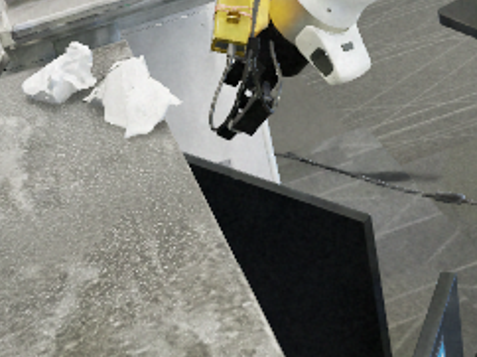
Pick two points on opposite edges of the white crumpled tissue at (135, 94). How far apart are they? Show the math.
Real size ~ 8.7 cm
Endpoints: (106, 121), (152, 79)
Size in the image = sqrt((152 - 106)**2 + (121 - 79)**2) = 62 px
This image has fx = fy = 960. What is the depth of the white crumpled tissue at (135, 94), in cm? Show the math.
Distance = focal length * real size / size in the image = 960 * 8.7 / 62 = 134.7 cm
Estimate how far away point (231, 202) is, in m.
1.50
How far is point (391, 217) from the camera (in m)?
2.42
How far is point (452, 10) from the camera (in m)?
1.49
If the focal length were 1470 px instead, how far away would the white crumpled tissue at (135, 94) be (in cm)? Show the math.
Distance = focal length * real size / size in the image = 1470 * 8.7 / 62 = 206.3 cm
